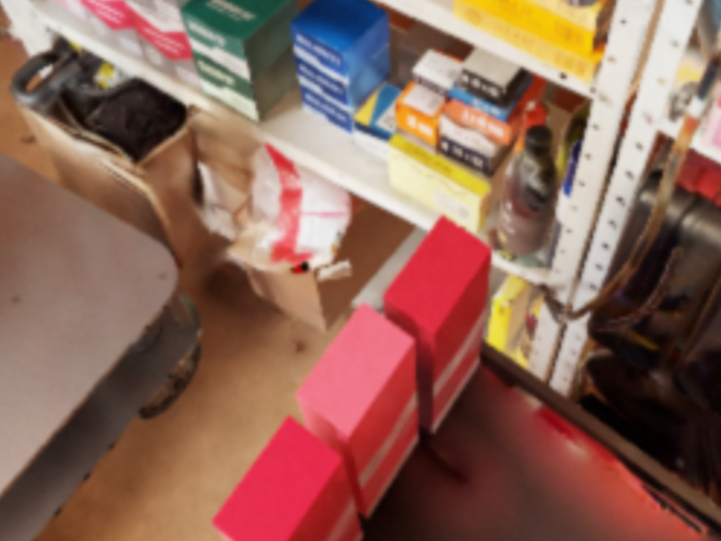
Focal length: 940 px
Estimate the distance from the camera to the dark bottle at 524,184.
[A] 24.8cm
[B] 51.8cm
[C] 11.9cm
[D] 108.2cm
[D]
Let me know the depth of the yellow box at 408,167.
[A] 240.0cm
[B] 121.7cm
[B]
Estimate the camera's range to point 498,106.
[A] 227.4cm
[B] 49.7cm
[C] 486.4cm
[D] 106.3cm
[D]
